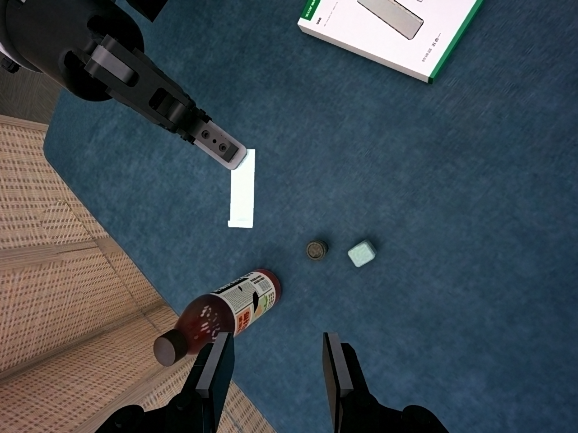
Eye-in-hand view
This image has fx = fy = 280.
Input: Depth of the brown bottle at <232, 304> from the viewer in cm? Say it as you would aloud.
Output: Thirty-three centimetres.
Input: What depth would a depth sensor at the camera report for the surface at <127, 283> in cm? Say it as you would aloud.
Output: One hundred twenty-two centimetres.
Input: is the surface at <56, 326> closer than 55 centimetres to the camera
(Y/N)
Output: N.
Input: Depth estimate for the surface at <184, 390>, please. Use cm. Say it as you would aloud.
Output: Eleven centimetres.
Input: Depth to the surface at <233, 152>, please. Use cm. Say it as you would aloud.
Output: Twenty-one centimetres.
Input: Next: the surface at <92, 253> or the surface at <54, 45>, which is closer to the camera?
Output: The surface at <54, 45>.
